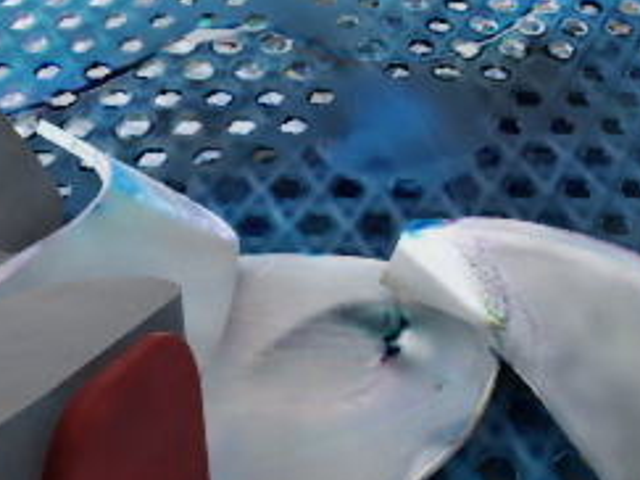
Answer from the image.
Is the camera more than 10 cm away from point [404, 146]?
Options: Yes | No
Yes
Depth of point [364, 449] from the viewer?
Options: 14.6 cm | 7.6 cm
14.6 cm
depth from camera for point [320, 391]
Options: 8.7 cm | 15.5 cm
15.5 cm
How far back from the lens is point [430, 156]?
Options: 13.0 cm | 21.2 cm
21.2 cm
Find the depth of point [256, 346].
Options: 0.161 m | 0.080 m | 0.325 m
0.161 m
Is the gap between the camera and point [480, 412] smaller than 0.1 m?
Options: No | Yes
No
